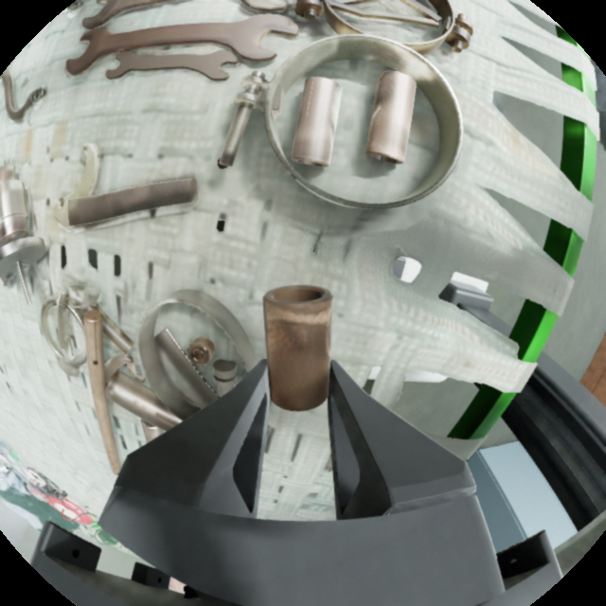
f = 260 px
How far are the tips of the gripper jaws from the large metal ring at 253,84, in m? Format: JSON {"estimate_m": 0.179}
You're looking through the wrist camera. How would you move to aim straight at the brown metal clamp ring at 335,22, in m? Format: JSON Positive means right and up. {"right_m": 0.026, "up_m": 0.213}
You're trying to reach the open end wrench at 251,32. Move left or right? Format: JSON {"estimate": "left"}
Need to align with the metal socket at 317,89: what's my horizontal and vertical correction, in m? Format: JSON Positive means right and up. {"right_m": 0.011, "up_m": 0.143}
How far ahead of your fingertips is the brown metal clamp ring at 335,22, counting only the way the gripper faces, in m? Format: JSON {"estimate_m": 0.110}
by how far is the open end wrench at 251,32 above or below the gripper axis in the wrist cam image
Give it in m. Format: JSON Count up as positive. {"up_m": 0.210}
